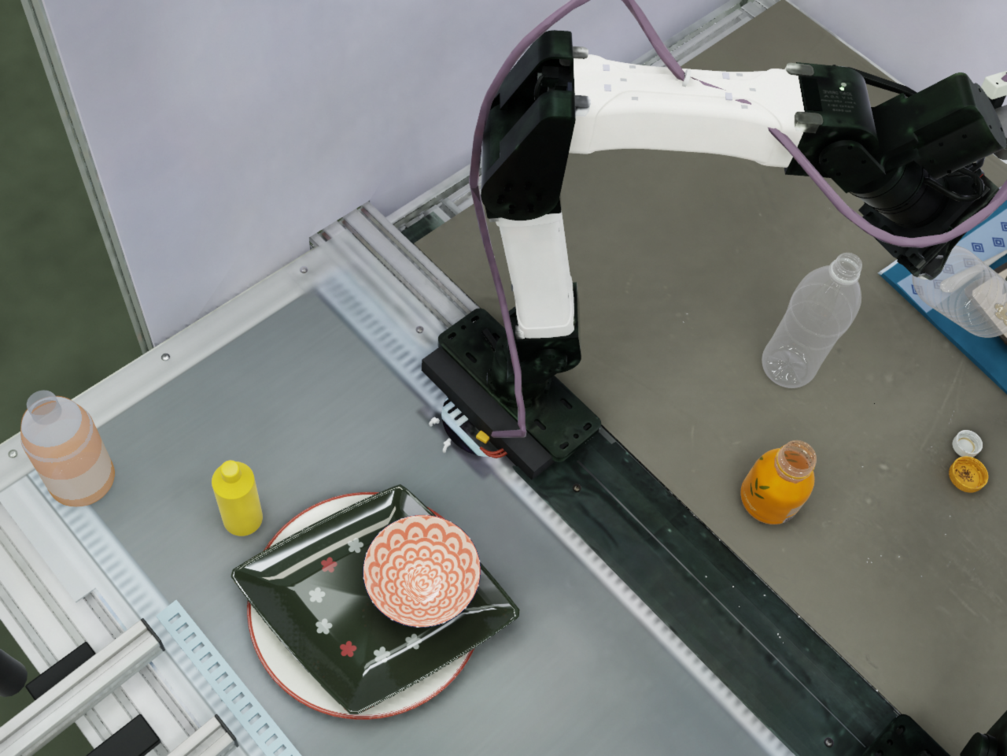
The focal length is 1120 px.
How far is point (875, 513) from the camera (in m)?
1.225
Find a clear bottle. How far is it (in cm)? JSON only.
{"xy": [803, 355], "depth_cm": 122.9}
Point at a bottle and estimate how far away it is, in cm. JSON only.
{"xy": [48, 427], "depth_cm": 102.1}
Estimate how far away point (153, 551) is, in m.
1.122
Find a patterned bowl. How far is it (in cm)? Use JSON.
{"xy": [398, 566], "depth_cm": 109.9}
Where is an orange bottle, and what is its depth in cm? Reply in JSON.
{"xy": [767, 478], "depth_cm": 115.0}
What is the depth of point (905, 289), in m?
1.378
